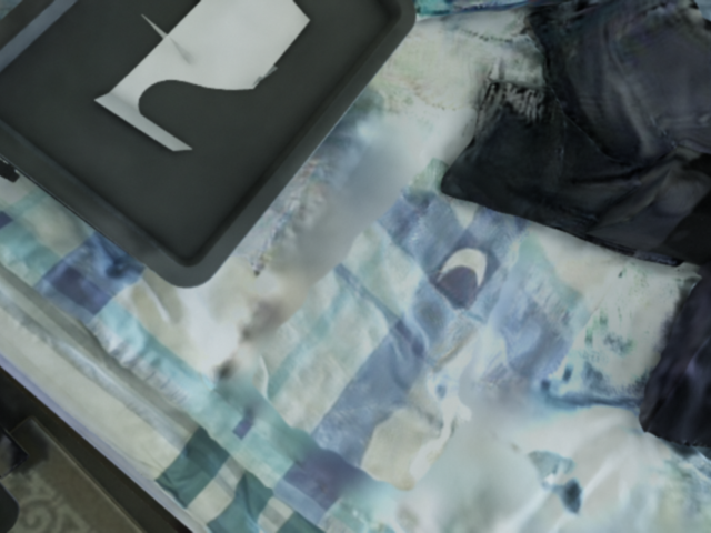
- how much further is the dark grey jacket at (x=667, y=79) than the surface at (x=231, y=479) from the cam
- 11.4 cm
- how much further is the surface at (x=640, y=84) than the white card at (x=227, y=43) from the cam
- 16.6 cm
- how much further is the surface at (x=439, y=43) than the surface at (x=383, y=3) from the cam
- 12.8 cm
- Quick one: depth of the surface at (x=46, y=203)?
- 60.3 cm
- Checking: how far is the surface at (x=224, y=323) from my camera right now?
- 64.4 cm
